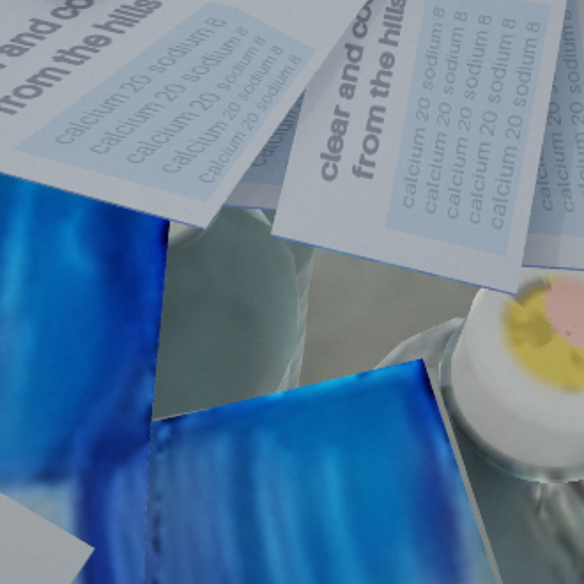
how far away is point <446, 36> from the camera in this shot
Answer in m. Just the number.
0.178
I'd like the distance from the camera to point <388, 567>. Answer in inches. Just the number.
5.6
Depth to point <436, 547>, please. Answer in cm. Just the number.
14.3
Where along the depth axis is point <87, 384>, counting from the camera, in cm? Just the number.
14.8
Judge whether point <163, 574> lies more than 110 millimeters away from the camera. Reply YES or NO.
YES.
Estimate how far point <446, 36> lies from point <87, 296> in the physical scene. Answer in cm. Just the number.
6.8
